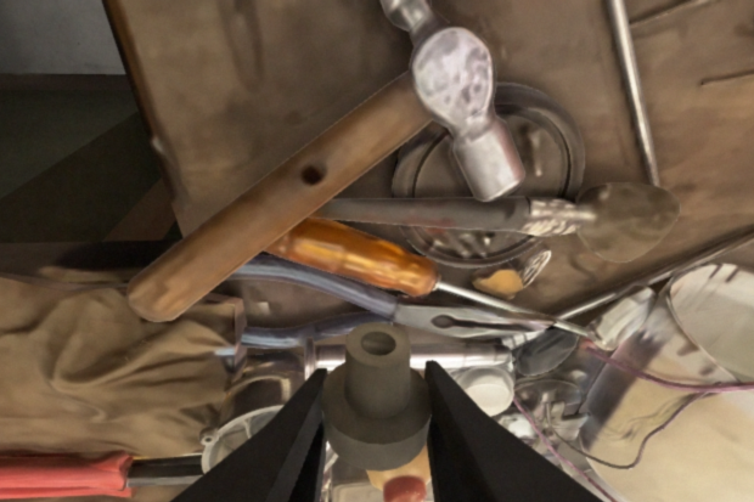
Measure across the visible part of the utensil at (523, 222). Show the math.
Actual size ≈ 14.4 cm
Endpoints: (361, 222), (676, 222)
Apparent size = 676 - 361 = 315 px
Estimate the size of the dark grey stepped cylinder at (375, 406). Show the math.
Actual size ≈ 3.9 cm
Endpoints: (364, 323), (385, 470)
Apparent size = sqrt((385 - 364)^2 + (470 - 323)^2) = 148 px
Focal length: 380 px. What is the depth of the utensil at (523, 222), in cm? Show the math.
Depth = focal length * actual size / apparent size = 380 * 14.4 / 315 = 17.4 cm
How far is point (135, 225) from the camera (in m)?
0.569
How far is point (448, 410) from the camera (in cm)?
8.1
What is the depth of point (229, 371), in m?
0.212
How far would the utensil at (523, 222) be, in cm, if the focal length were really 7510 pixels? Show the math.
Depth = focal length * actual size / apparent size = 7510 * 14.4 / 315 = 343.3 cm
